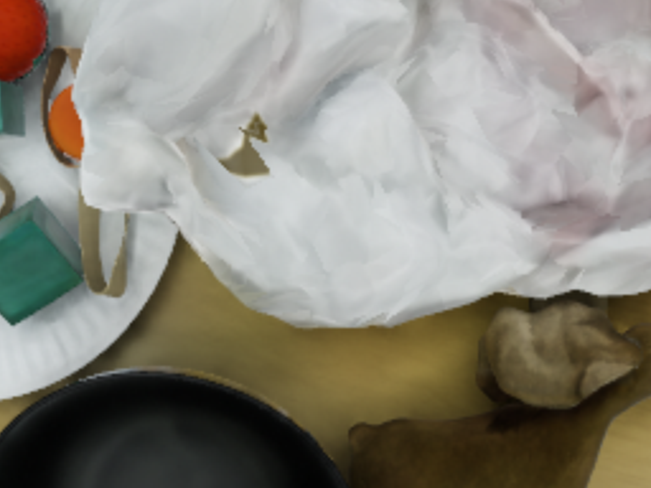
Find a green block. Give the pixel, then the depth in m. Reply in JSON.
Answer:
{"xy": [13, 255], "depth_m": 0.324}

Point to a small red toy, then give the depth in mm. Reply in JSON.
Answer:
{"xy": [13, 34], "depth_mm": 316}

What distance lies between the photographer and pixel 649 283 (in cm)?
34.2

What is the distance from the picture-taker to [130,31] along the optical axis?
10.30 inches

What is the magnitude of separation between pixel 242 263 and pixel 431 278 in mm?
80

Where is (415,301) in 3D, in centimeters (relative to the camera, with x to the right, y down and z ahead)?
(3.6, 2.3, 32.4)

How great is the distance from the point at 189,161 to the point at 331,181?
55 millimetres

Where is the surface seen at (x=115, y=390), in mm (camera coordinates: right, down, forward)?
(-93, 65, 347)

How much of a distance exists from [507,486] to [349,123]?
0.167 meters

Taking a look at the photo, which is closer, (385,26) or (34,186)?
(385,26)

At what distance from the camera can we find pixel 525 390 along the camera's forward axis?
1.098ft

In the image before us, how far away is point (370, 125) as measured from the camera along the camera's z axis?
0.319 metres

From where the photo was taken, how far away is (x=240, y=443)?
0.368 meters

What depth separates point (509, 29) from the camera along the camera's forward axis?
0.352 m

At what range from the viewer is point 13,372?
353 mm

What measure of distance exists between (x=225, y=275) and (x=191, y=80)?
0.233 ft

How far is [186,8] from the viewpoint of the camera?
26.5cm
